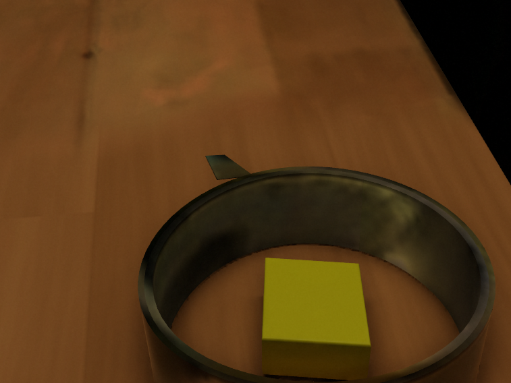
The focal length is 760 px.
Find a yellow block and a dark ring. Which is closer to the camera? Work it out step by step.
Yellow block: at (296, 319), depth ≈ 18.9 cm
Dark ring: at (355, 199), depth ≈ 22.0 cm
Compare the depths: 18.9 < 22.0
Answer: yellow block
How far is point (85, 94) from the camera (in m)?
0.296
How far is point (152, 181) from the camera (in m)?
0.255
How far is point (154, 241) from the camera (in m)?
0.193
